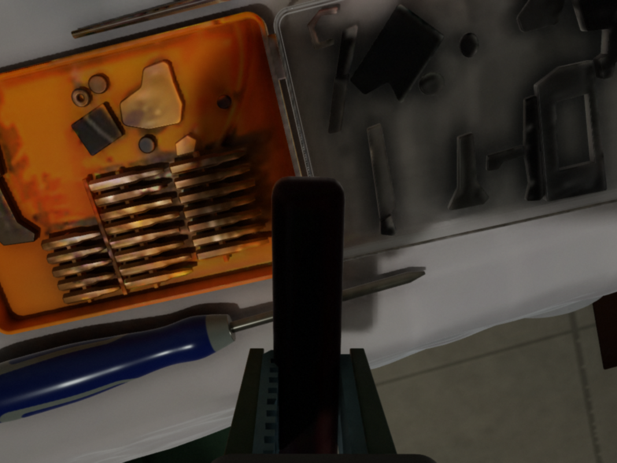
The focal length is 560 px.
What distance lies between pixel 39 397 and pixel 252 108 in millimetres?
130

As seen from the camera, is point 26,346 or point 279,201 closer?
point 279,201

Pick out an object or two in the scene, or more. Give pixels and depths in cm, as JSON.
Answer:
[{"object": "long dark bar", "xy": [298, 227], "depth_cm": 11.9}, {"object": "blue handled screwdriver", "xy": [88, 366], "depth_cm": 20.1}]

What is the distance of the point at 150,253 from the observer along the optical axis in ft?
0.655

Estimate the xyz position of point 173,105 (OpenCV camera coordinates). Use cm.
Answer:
(-4.5, -4.3, 18.7)

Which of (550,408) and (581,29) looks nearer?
(581,29)

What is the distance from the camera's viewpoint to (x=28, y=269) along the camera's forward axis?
0.207 m

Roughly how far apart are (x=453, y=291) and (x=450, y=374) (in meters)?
0.937

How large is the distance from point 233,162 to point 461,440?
3.601ft

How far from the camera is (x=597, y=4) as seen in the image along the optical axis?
176 millimetres

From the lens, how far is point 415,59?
184 mm

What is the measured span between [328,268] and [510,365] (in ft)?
3.508

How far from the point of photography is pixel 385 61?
0.603 ft

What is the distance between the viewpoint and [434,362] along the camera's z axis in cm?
108.1

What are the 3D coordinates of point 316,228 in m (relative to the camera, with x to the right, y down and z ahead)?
(0.002, -0.001, 0.119)

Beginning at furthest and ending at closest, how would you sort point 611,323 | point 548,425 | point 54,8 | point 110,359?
point 548,425, point 611,323, point 110,359, point 54,8

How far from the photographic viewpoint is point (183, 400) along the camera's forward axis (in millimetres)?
229

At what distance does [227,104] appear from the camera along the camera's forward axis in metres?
0.187
